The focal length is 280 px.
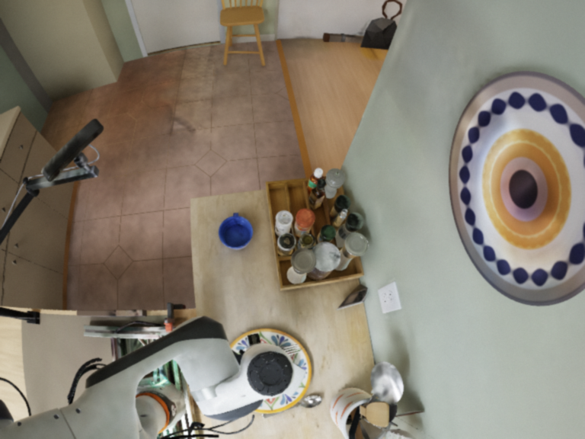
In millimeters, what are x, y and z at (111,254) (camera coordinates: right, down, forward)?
(-1311, 251, 1729)

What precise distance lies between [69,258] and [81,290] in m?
0.289

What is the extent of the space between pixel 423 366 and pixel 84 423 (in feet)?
2.009

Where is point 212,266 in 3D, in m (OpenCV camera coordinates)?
(-0.259, 0.151, 0.870)

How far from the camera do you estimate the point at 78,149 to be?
1.529ft

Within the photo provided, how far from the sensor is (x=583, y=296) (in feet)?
0.556

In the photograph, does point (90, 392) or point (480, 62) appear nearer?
point (90, 392)

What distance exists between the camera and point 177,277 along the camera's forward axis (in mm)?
1721

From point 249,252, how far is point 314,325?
310mm

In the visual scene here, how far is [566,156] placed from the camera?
0.172 metres

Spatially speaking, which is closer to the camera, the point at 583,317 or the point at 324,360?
the point at 583,317

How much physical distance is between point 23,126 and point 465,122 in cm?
217.9

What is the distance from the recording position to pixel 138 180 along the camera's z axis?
1.967 meters

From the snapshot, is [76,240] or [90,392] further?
[76,240]

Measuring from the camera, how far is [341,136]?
7.441 feet

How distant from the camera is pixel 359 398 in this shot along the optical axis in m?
0.619

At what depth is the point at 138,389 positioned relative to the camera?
0.644 meters
